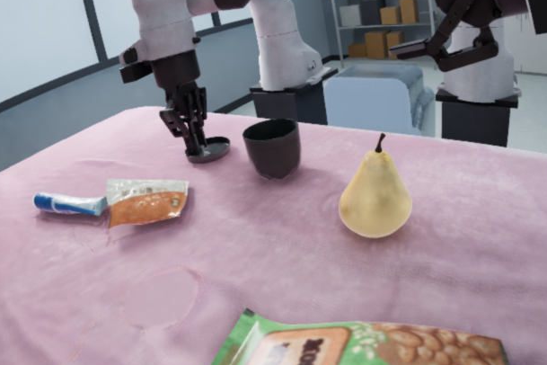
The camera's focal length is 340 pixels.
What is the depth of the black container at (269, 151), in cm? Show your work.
Physical size ≈ 7.1 cm
Edge pixels: (248, 156), (300, 143)
Size in pixels = sqrt((300 - 248)^2 + (156 - 143)^2) = 54 px
Depth = focal length * physical size / size in pixels = 340 * 7.1 / 54 = 44.7 cm
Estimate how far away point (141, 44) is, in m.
0.483
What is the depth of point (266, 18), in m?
0.804
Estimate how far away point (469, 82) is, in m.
0.561
